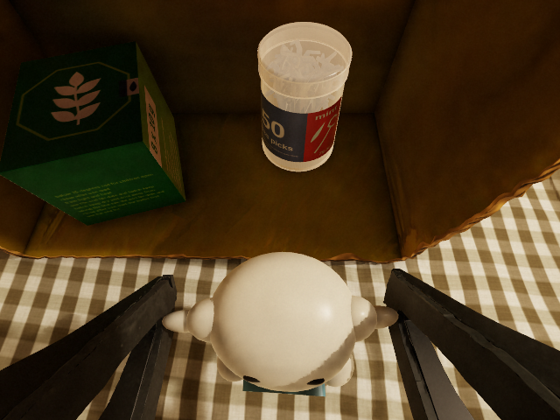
Report the point-to-point distance between the spot at (408, 38) and the floss pick jar seen at (289, 87). Answer in cm.
=> 10.1
Taking depth into account, what's the distance between the white toy seen at (306, 304) and the green box seen at (74, 142), in cm?
=> 15.9
Camera distance of the white toy seen at (306, 304), in cm?
=> 7.4
